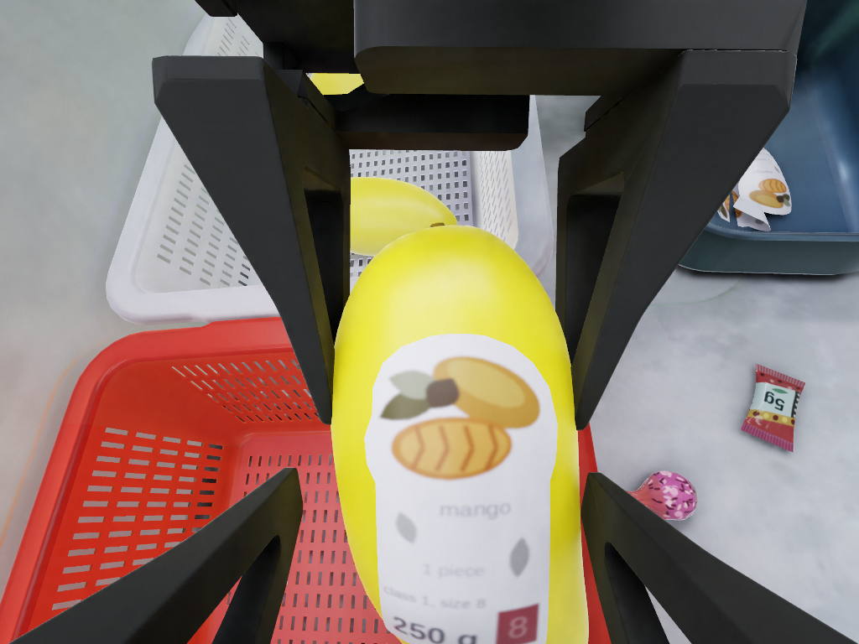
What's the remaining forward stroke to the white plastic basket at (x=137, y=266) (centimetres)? 16.9
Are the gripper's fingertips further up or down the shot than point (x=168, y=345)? Down
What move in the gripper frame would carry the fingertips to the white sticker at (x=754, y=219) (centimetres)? right by 23.2, up by 2.1 and forward by 24.7
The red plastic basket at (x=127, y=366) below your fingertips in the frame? Nope
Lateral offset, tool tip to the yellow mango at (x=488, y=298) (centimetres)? right by 1.0
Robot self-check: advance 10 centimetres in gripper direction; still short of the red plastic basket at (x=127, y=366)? Yep
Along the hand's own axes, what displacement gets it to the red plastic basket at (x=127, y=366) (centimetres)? left by 17.4, down by 3.9 and forward by 12.1
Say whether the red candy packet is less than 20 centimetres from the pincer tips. Nope
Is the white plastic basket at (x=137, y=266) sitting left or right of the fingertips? left
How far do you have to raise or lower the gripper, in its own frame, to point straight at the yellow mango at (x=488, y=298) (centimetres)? up by 4.7
